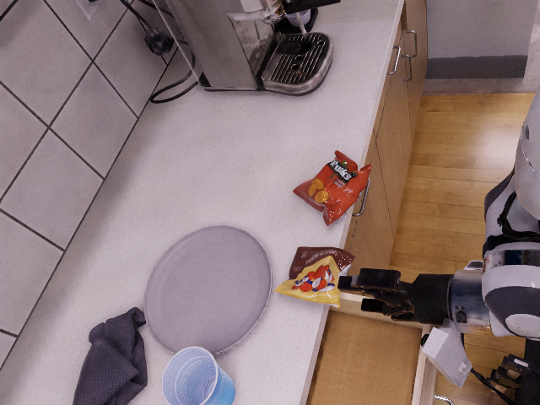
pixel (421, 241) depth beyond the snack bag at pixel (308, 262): 88.7 cm
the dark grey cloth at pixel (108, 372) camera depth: 78.0 cm
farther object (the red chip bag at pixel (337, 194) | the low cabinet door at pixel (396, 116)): The low cabinet door
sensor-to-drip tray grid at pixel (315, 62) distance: 104.9 cm
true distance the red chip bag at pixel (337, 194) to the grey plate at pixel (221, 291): 28.7 cm
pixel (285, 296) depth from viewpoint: 81.0 cm
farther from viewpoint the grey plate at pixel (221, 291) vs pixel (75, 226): Pixel (75, 226)
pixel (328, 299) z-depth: 73.6 cm
